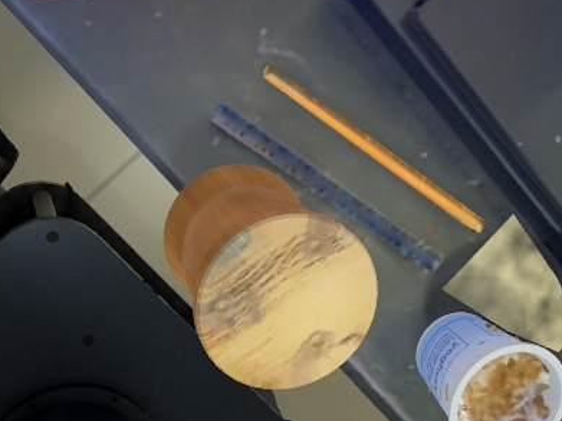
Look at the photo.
> Distance from the metal scraper at [490, 288] to the wooden cylinder at [247, 293] in mm?
223 millimeters
> The orange stick at [476, 227] is how far from the camera in mm?
642 millimeters
> Can you see whether the plastic cup at [489, 368] or the wooden cylinder at [247, 293] is farther from the camera?
The plastic cup
> Which one is more distant from the lens: point [42, 309] or the metal scraper at [490, 288]?
Point [42, 309]
> point [515, 29] vs point [38, 341], which is further away
Point [38, 341]
> How far apart, point to point, are the orange stick at [476, 227] and the plastic cup at [489, 368] in mm?
88 millimeters
